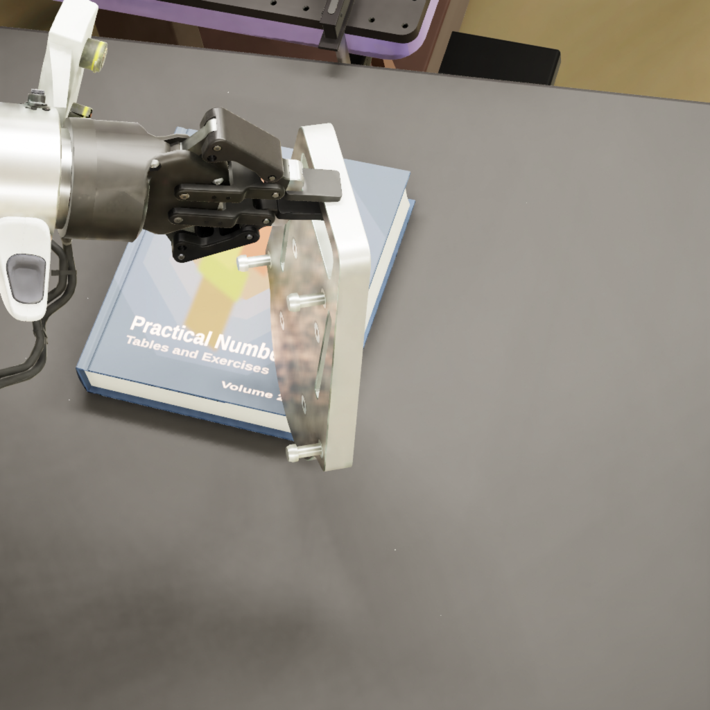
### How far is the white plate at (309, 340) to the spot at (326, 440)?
0.07 m.

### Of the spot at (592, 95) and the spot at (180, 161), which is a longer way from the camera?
The spot at (592, 95).

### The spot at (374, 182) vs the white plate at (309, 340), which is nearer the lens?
The white plate at (309, 340).

